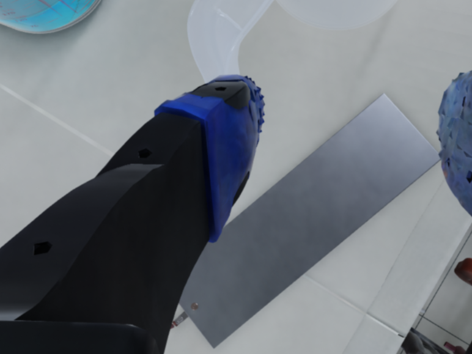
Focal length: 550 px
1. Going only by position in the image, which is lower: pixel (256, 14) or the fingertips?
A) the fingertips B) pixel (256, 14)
A)
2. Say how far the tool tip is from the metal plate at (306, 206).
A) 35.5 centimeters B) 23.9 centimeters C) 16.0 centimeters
C)
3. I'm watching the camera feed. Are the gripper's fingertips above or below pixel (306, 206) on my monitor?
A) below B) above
B)
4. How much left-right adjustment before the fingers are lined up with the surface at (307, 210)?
left 0.1 centimeters
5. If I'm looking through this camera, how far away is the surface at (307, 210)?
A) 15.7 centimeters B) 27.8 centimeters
B)
